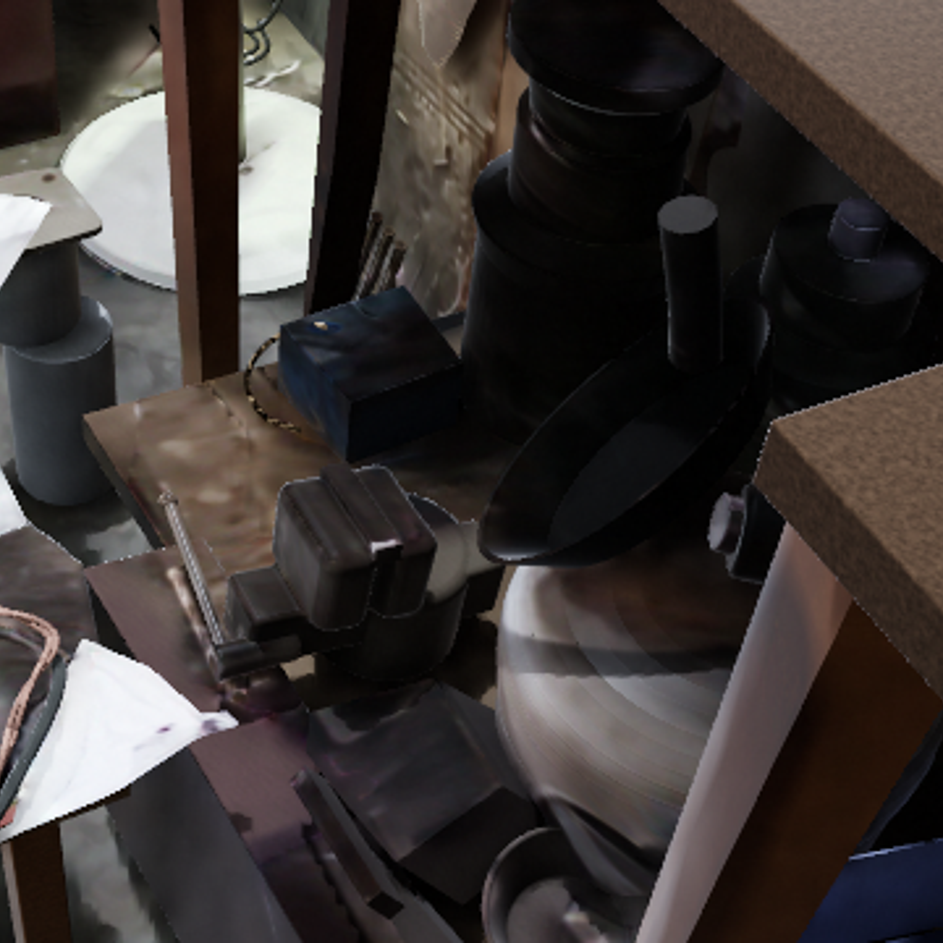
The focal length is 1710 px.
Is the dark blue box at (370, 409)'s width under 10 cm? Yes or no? no
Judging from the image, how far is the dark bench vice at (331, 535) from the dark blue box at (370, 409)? about 28.4 cm
